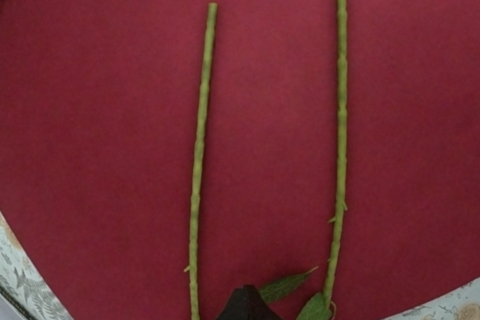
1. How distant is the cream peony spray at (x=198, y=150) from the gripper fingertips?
111 mm
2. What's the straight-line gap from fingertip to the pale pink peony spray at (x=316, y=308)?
111 mm
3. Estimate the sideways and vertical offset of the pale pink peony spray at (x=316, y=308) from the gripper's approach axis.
62 mm to the right, 44 mm down
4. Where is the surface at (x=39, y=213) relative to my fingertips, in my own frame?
217 mm to the left, 20 mm up, 137 mm forward
